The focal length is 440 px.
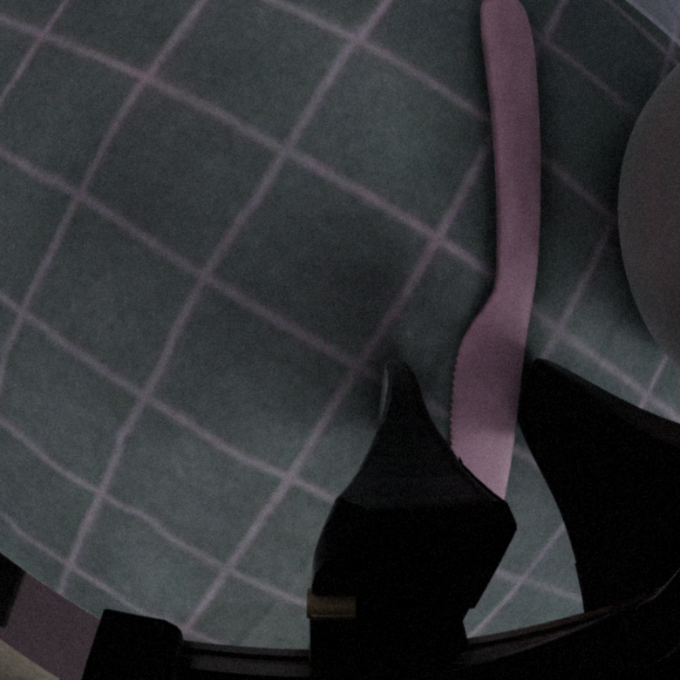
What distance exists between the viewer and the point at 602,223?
0.391 feet

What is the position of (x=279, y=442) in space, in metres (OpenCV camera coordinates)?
(-0.017, 0.029, 0.122)

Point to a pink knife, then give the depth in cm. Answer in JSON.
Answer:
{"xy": [501, 324], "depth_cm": 11.8}

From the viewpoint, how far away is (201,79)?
104mm

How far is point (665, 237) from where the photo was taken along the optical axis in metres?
0.081

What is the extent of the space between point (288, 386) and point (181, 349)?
0.031m

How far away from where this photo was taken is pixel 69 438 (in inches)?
4.65

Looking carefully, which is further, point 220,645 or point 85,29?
point 85,29

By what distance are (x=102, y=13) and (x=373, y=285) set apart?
0.121 m

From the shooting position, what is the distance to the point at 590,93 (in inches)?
4.41

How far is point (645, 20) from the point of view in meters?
0.108

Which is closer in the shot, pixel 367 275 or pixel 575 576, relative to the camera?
pixel 367 275

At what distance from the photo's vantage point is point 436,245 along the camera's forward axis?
0.383ft

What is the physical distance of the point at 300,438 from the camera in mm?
123

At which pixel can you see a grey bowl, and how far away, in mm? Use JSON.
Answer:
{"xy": [670, 308], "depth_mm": 87}

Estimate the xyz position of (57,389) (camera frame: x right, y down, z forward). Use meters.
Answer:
(-0.085, 0.016, 0.116)

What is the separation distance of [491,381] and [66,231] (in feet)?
0.424

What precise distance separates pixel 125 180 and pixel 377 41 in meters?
0.082
